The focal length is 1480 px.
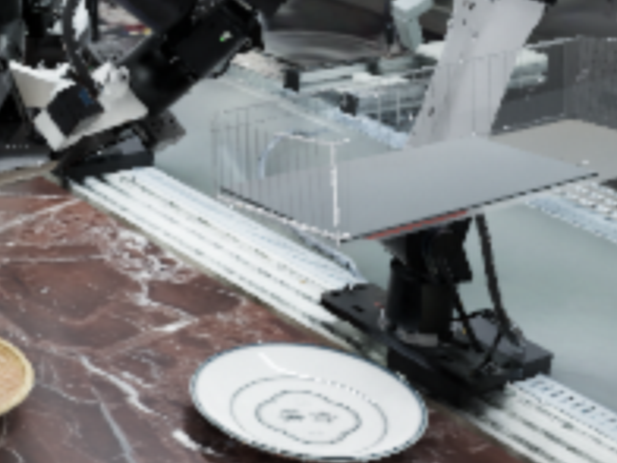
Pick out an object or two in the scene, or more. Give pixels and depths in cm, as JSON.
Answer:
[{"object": "white plate", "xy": [363, 423], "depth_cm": 130.3}]

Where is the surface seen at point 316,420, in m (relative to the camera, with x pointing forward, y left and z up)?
(1.295, -0.005, -0.161)

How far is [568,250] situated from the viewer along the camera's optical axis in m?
1.767

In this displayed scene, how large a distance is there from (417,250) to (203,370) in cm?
21.9

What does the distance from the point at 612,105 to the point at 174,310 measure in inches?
24.94

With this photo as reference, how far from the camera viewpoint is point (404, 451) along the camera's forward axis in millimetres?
1281

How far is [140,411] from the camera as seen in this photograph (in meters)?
1.279

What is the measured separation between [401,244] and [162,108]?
270mm

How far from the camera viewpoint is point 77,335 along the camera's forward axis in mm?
1391

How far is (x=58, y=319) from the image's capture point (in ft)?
4.645

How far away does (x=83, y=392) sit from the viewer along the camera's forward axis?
1295 mm

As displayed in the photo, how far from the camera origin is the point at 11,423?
122.9 cm

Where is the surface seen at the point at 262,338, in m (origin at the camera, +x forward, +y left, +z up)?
(1.438, 0.045, -0.103)

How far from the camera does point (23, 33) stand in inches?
58.54

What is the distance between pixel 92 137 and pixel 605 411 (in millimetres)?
532
